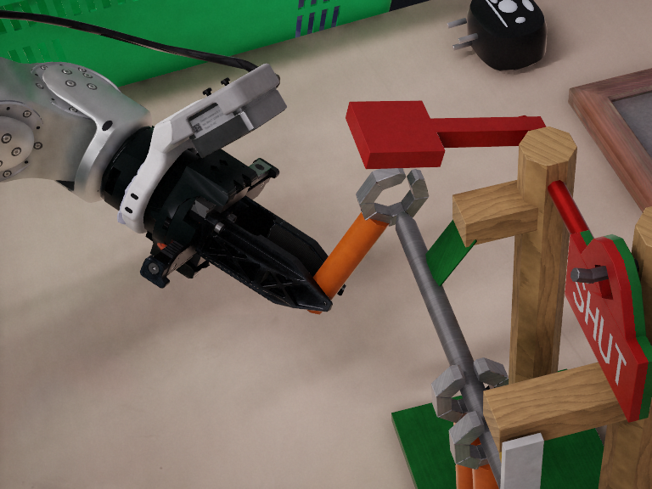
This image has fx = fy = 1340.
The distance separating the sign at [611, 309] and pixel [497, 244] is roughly 37 centimeters.
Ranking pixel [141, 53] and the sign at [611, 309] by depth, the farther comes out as pixel [141, 53].
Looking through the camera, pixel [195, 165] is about 71 centimeters away.
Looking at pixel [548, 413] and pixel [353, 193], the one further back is pixel [353, 193].
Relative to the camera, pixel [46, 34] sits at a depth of 93 centimeters.
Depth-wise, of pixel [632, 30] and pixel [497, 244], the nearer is pixel [497, 244].
